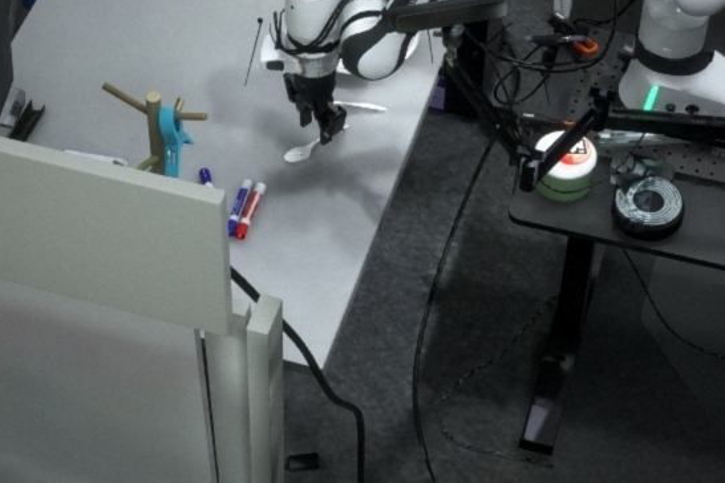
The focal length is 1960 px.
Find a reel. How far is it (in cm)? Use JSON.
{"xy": [638, 210], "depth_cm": 324.0}
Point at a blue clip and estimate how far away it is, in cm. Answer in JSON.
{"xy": [169, 129], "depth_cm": 301.0}
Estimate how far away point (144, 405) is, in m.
2.23
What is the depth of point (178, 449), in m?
2.28
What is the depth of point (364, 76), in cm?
309.7
